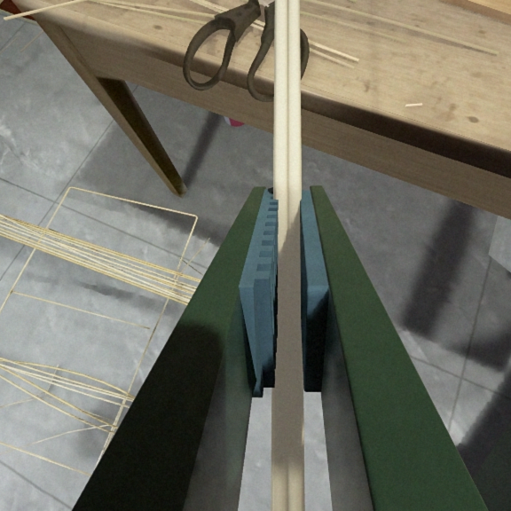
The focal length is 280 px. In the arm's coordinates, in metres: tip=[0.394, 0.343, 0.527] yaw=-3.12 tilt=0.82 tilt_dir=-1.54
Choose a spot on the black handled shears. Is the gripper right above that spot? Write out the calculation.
Black handled shears: at (247, 13)
Where the gripper would land: (294, 327)
Error right in the image ≈ -0.041 m
Error up in the image ≈ 0.261 m
Image right, in the arm's axes = (cos(yaw), sin(yaw)) = (cos(-3.12), sin(-3.12)) = (-1.000, -0.022)
Image up, in the arm's axes = (-sin(yaw), cos(yaw)) = (0.022, -1.000)
Move = error right * image right + error up * image up = -0.041 * (-1.000, -0.022) + 0.261 * (0.022, -1.000) = (0.047, -0.260) m
Target = tip + move = (0.394, 0.343) + (0.047, -0.260) = (0.441, 0.083) m
Distance to move = sqrt(0.047^2 + (-0.260)^2) = 0.264 m
Lined up (within 0.02 m)? 0.264 >= 0.02, so no
